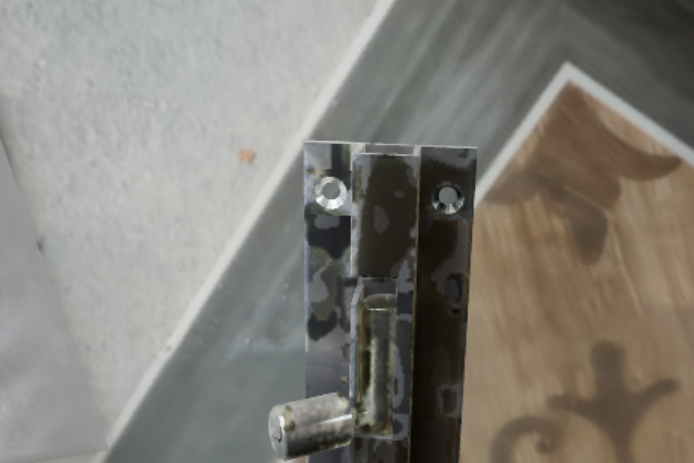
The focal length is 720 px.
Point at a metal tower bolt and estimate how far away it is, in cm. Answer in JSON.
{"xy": [402, 358], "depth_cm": 13.7}
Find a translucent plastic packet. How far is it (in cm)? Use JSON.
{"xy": [5, 298], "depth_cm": 21.2}
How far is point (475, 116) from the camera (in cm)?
19.9
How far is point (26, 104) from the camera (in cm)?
20.8
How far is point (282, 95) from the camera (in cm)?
20.2
